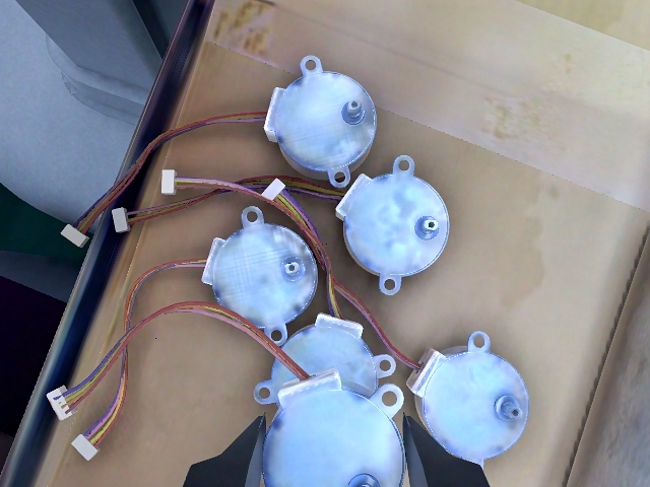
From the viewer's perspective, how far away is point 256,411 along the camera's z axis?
0.205 m

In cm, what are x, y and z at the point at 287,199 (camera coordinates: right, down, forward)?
(-1.4, -1.7, 20.6)

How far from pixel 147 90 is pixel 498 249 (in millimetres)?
524

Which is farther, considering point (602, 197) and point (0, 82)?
point (0, 82)

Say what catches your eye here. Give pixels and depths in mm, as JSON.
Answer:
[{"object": "round wired module", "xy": [387, 239], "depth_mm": 192}]

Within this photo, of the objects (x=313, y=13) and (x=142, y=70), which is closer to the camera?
(x=313, y=13)

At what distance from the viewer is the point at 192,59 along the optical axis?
8.56 inches

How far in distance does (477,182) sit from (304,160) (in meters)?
0.069

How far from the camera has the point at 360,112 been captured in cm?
19.3

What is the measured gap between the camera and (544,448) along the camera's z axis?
0.203m

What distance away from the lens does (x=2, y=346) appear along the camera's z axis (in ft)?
1.841

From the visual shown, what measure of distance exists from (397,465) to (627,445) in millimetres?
89

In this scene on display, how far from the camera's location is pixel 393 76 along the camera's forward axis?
0.216m

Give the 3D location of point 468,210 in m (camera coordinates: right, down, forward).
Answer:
(0.056, -0.013, 0.211)

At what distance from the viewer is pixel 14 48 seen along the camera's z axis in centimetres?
71.0

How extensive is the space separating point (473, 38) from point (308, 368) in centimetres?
14.4

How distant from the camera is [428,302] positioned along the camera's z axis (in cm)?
20.8

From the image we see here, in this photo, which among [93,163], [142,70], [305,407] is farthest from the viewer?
[93,163]
